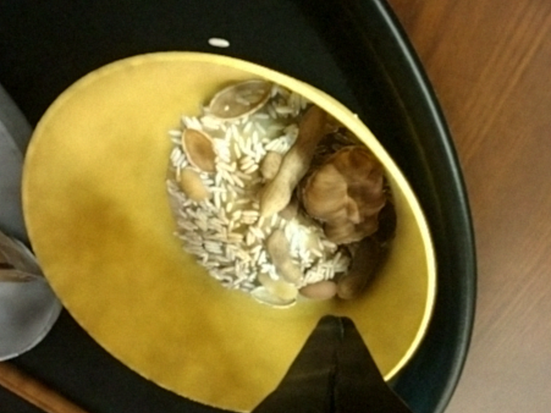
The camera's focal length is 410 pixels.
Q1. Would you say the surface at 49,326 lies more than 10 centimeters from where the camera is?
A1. Yes

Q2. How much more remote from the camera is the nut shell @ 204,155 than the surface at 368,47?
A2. Around 3.7 centimeters

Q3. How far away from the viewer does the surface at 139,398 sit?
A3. Around 24.4 centimeters

